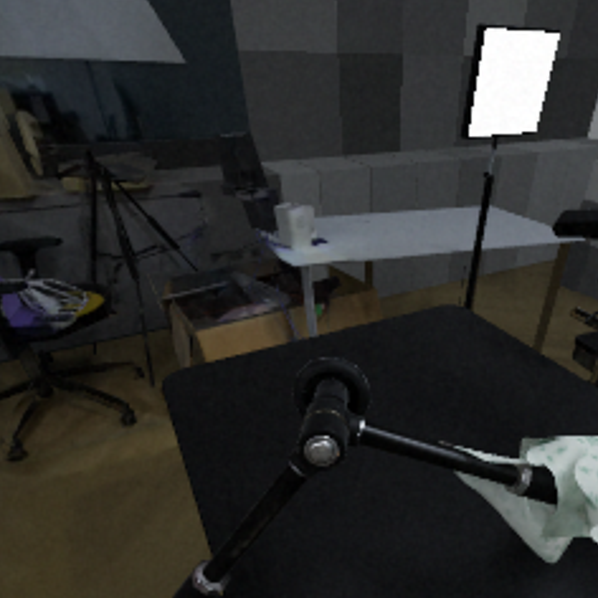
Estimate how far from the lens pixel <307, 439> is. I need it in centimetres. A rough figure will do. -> 30 cm
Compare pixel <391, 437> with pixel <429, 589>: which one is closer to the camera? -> pixel <391, 437>
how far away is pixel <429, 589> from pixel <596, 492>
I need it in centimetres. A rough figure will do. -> 22 cm
